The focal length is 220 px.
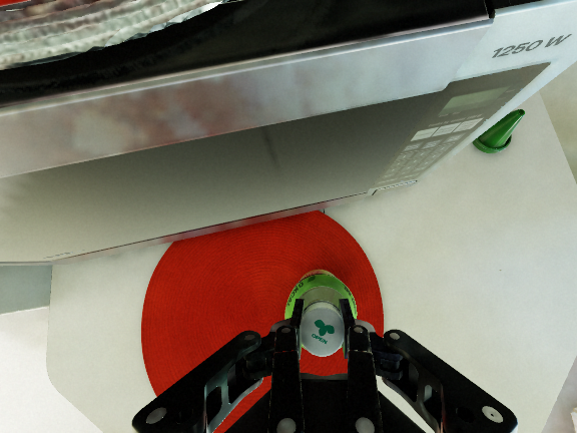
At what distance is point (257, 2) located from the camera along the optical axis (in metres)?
0.092

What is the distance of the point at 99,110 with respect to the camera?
0.103 metres

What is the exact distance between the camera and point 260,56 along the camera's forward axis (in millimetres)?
91

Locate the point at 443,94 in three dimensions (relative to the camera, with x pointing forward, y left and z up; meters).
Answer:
(0.127, -0.098, 0.076)

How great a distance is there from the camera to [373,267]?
350 millimetres

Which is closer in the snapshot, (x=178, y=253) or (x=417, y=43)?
(x=417, y=43)

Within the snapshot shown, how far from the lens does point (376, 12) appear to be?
87 millimetres

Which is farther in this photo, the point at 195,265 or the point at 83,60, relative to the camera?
the point at 195,265

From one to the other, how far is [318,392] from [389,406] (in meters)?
0.028

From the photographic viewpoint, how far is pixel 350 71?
9.7cm

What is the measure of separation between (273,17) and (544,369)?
535 mm

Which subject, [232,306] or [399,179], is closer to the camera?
[399,179]

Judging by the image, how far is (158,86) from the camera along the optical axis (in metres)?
0.095

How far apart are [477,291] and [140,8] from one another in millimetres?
467

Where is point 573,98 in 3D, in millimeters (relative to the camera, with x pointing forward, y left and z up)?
(431, -666, 275)

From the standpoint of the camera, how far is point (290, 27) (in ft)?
0.296

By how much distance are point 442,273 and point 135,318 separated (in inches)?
19.28
